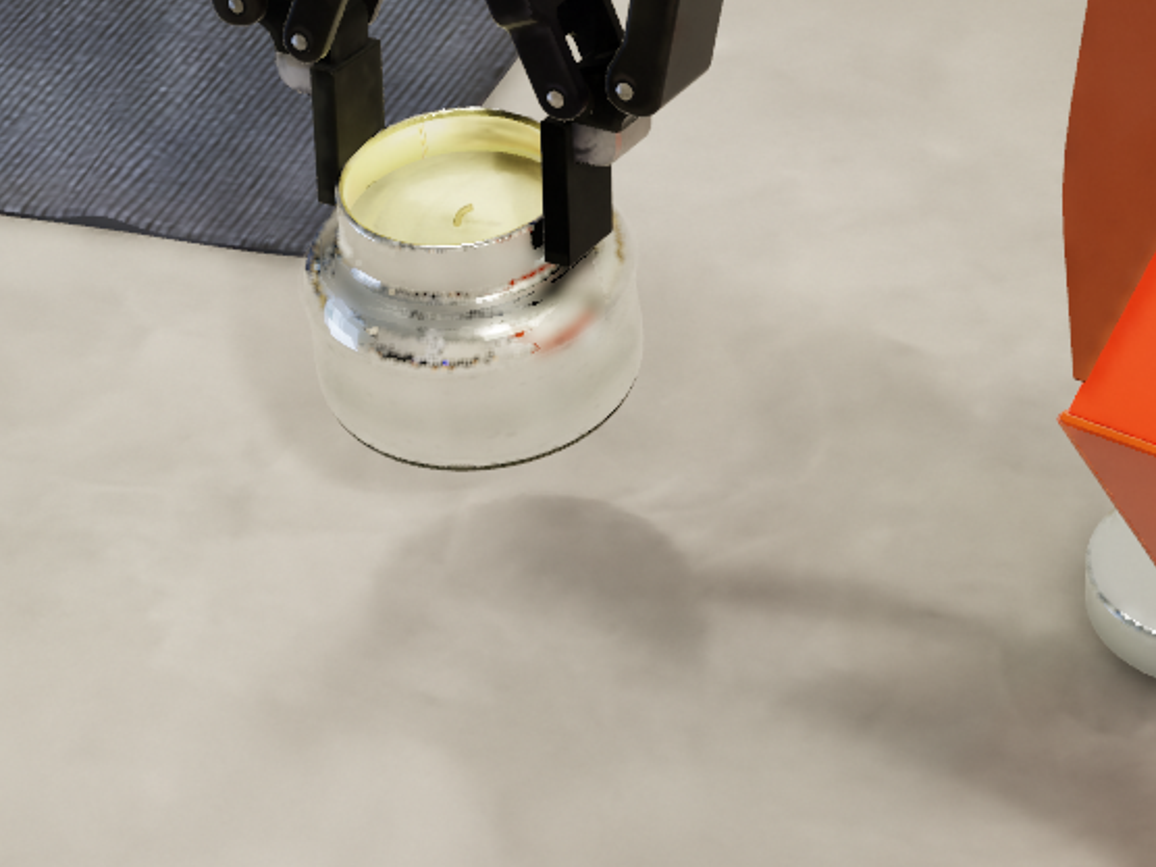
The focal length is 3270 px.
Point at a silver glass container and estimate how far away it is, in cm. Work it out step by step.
Pixel: (431, 344)
Opposite edges: (463, 108), (475, 471)
Size in pixels = √((475 - 463)² + (471 - 108)²) = 363 px
True size ≈ 9.1 cm
Distance from the camera = focal length × true size / size in pixels = 3270 × 9.1 / 363 = 82.0 cm
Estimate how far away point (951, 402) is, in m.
0.870
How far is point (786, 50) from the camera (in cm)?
102.0
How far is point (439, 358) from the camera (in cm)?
77.0
